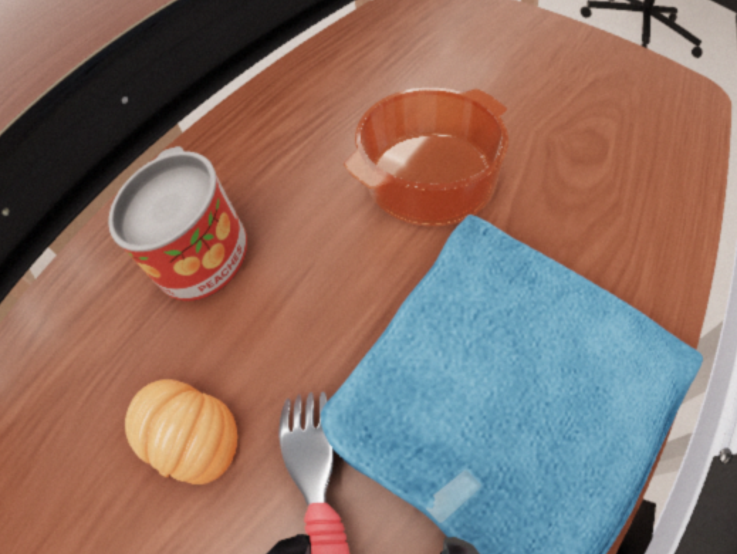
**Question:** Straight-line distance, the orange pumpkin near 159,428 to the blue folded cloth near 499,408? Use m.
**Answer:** Around 0.151 m

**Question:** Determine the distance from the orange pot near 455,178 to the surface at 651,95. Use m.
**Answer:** Around 0.212 m

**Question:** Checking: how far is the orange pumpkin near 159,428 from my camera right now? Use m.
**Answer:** Around 0.172 m

